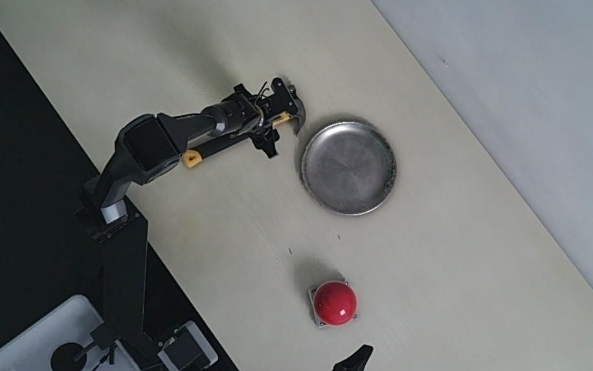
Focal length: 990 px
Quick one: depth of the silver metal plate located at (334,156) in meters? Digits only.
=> 2.10
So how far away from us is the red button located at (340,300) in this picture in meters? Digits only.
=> 1.98
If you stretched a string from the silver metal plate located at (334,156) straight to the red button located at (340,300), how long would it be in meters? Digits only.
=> 0.32
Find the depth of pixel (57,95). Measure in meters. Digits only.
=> 2.07
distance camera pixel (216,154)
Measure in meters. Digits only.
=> 2.08
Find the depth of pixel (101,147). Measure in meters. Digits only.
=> 2.06
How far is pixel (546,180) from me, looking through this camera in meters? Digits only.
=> 1.96
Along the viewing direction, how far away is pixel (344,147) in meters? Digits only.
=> 2.11
